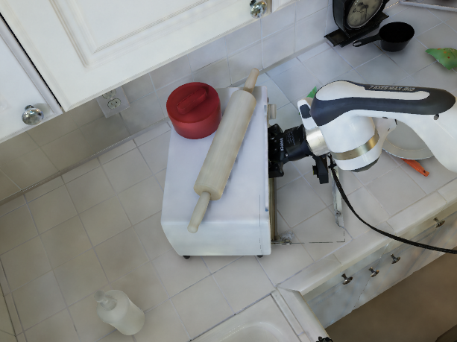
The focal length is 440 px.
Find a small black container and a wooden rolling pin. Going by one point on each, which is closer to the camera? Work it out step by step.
Small black container: pixel (391, 31), depth ≈ 134.5 cm
Wooden rolling pin: pixel (229, 132), depth ≈ 93.0 cm
Comparison: 93.0 < 134.5
Answer: wooden rolling pin
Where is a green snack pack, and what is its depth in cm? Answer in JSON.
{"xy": [449, 57], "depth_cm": 126.9}
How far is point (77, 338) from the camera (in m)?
1.022
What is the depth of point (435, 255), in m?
1.773
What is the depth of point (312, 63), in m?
1.344
